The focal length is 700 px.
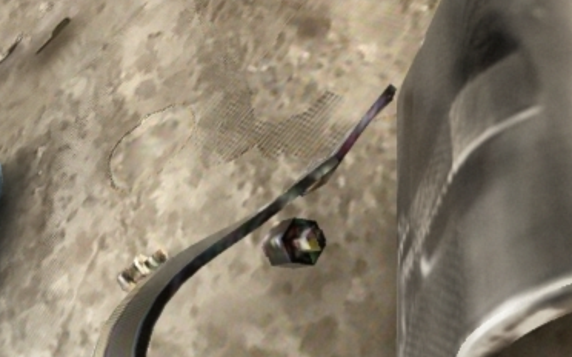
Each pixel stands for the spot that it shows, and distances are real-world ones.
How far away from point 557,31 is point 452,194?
0.05 meters

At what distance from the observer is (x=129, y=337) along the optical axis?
163mm

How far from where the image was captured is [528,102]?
7.09 inches

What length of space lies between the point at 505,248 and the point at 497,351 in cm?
2.5

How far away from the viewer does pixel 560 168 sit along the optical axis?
167mm

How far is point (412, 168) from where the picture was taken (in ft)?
0.84

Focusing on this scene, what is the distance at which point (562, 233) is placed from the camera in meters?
0.16

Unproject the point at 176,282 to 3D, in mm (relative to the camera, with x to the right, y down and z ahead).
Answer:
(-27, 26, 171)

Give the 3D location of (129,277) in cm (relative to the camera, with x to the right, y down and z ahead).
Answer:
(-7.5, 4.8, 33.1)

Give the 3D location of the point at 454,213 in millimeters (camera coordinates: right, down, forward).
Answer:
(45, 10, 191)

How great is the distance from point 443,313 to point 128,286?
0.18 m

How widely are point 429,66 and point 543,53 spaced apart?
2.49 inches

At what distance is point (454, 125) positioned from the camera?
7.97 inches

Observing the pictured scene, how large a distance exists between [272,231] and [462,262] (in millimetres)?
83

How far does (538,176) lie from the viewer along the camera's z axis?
0.17 metres

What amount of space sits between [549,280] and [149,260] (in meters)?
0.21

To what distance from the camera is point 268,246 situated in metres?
0.24

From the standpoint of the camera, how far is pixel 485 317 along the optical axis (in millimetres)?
163
